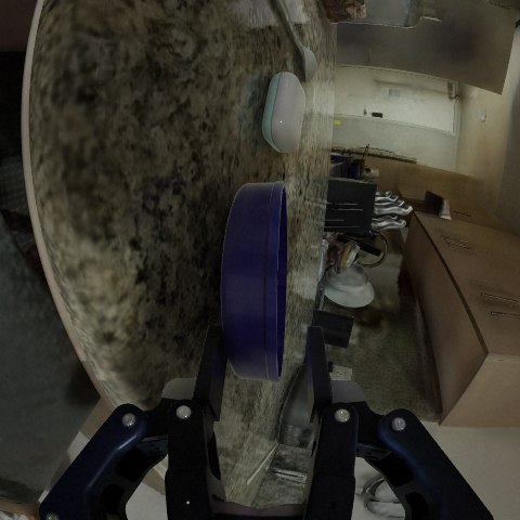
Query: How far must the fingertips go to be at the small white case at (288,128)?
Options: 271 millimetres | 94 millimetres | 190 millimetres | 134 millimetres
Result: 134 millimetres
